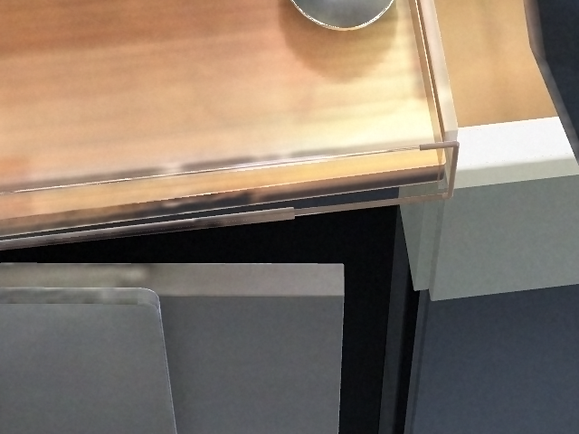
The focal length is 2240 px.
Query: At what distance from the camera does point 358,325 appear in millimeters?
Result: 753 mm, roughly.
Query: Depth comparison between point 296,292 and point 505,320: which is farther?
Result: Point 505,320 is further away.
Query: whether point 94,312 is farther from the viewer than point 475,409
(Y/N)
Result: N.
Query: Work out how far point 36,394 is from the camera's viewpoint. I need it in millimeters.
Result: I'd say 626 mm.
Query: Judging from the image, how far is point 475,409 from point 488,328 in millimeters?
Result: About 66 mm, straight-line.
